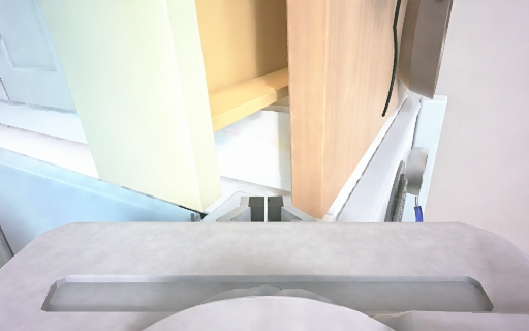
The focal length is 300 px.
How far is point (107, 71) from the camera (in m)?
0.156
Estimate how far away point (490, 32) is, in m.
0.688
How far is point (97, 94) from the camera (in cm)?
16.9
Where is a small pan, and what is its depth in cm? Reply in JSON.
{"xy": [413, 177], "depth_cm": 58.4}
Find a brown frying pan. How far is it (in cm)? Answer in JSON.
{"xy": [428, 34], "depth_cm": 42.0}
